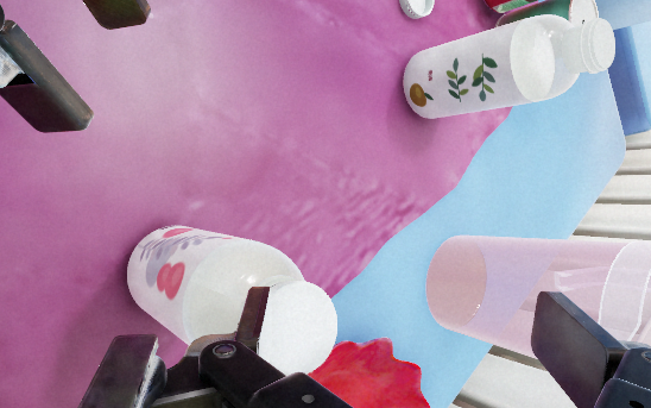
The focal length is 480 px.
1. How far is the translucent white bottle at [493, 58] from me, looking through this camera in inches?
15.7
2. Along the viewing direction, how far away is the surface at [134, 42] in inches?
12.9
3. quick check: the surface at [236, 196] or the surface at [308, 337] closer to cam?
surface at [308, 337]
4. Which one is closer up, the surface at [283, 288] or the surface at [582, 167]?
surface at [283, 288]
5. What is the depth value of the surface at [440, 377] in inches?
20.8
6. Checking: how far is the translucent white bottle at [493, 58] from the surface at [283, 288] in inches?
11.6
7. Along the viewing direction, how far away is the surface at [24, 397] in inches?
11.4
